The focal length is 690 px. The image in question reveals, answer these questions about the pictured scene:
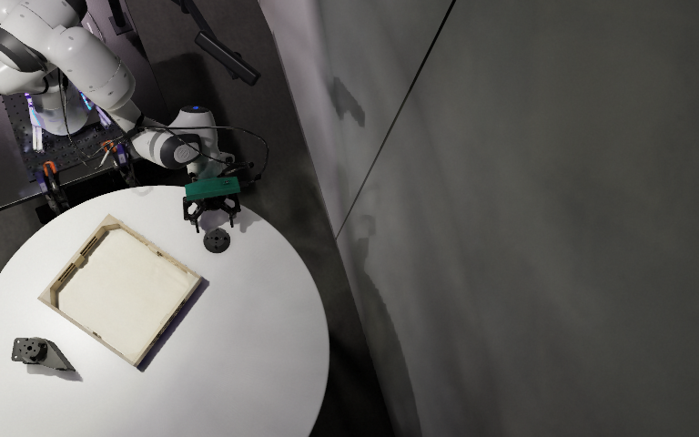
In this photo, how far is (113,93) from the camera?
1468 millimetres

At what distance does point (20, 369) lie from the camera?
1737mm

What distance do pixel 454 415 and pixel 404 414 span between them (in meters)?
0.644

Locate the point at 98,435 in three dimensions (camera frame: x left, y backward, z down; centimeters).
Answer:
(62.8, -171.9, 54.4)

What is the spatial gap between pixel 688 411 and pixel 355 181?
1613 mm

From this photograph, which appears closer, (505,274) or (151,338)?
(505,274)

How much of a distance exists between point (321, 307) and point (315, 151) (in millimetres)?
1239

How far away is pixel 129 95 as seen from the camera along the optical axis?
4.942 feet

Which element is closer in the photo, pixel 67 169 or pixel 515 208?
pixel 515 208

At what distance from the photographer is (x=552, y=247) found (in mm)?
1185

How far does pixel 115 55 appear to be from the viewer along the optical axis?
4.806 feet

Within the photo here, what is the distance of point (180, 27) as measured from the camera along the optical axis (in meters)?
3.259

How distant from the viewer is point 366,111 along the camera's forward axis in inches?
82.02

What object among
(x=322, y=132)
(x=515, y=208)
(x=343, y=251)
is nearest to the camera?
(x=515, y=208)

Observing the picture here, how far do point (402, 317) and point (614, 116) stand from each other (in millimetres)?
1424

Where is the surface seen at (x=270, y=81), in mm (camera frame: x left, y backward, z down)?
(372, -3245, -647)

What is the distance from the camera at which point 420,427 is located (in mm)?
2405

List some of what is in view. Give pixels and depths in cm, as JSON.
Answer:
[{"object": "black tapered disc", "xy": [210, 248], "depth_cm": 188.1}, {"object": "black angular support", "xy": [53, 359], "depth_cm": 167.1}, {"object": "wooden box", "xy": [120, 315], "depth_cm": 180.8}]
